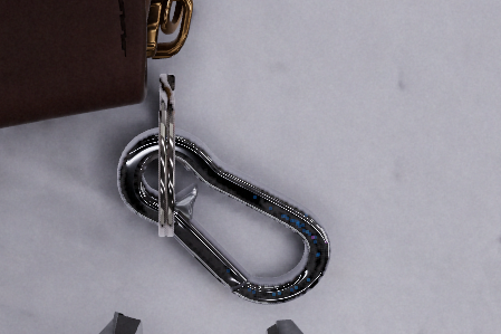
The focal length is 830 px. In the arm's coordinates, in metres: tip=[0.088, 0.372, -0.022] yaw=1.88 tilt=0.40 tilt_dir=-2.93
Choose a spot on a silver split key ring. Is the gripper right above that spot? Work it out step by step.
Silver split key ring: pixel (170, 189)
Where the gripper would land: (195, 239)
Offset right in the picture ≈ -0.005 m
Offset up in the picture ≈ 0.021 m
Picture right, in the arm's axes = (cos(yaw), sin(yaw)) = (cos(1.88), sin(1.88)) = (-0.304, 0.953)
Picture up, in the arm's axes = (-sin(yaw), cos(yaw)) = (-0.953, -0.304)
Move = offset right × picture right + offset up × picture up = -0.005 × (-0.304, 0.953) + 0.021 × (-0.953, -0.304) = (-0.018, -0.011) m
Goal = tip + move = (0.088, 0.372) + (-0.018, -0.011) = (0.070, 0.361) m
Distance to move = √((-0.018)² + (-0.011)²) = 0.021 m
Lined up (within 0.02 m)? 0.021 ≥ 0.02, so no
